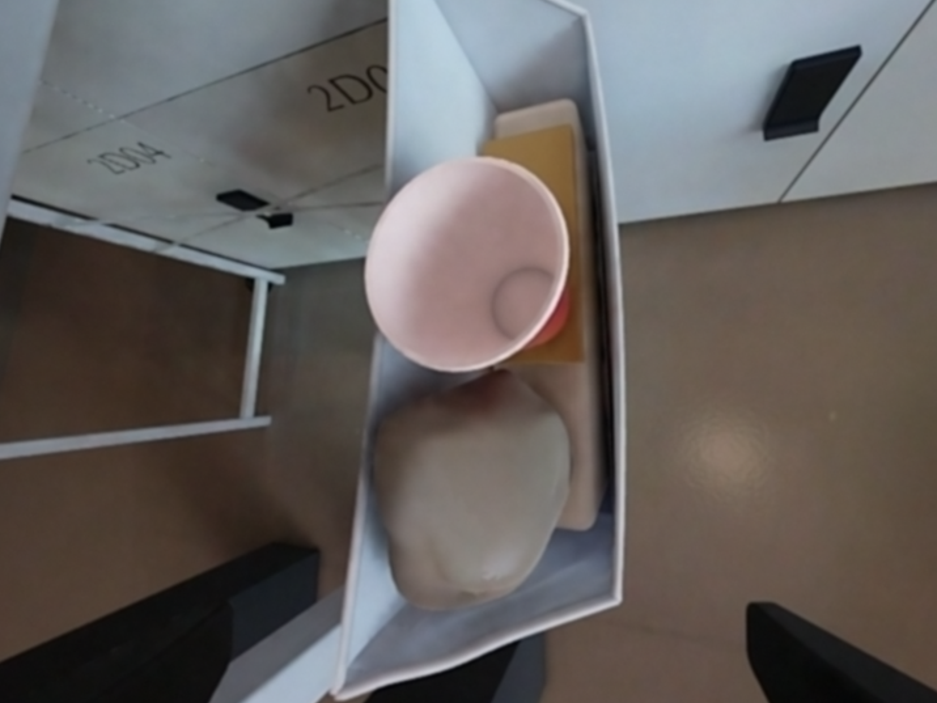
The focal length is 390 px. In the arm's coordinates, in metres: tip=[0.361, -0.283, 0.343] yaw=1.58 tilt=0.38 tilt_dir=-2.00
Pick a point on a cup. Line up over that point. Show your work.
Cup: at (490, 231)
Spot straight below the gripper: (612, 430)
Gap right in the picture ≈ -0.053 m
Gap up in the picture ≈ 0.126 m
Picture right, in the arm's axes = (cos(yaw), sin(yaw)) = (cos(1.58), sin(1.58)) = (-0.009, 1.000)
Picture up, in the arm's axes = (-sin(yaw), cos(yaw)) = (-1.000, -0.009)
Move = gap right · picture right + gap up · picture up = -0.053 · (-0.009, 1.000) + 0.126 · (-1.000, -0.009) = (-0.126, -0.054) m
New position = tip + move = (0.361, -0.283) + (-0.126, -0.054) = (0.235, -0.337) m
Length of the move = √((-0.126)² + (-0.054)²) = 0.137 m
Lined up already (within 0.02 m)? 0.137 ≥ 0.02, so no
